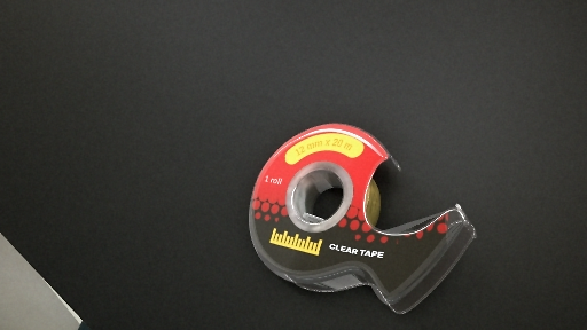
In this image, the depth of the clear tape dispenser at (349, 159) is roughly 23.6 centimetres.
As for the spot at (441, 86) and the spot at (506, 230), the farther away is the spot at (441, 86).
The camera sees the spot at (216, 61) at a depth of 31.9 centimetres.
The distance from the camera to the spot at (509, 79) is 22.8 centimetres.
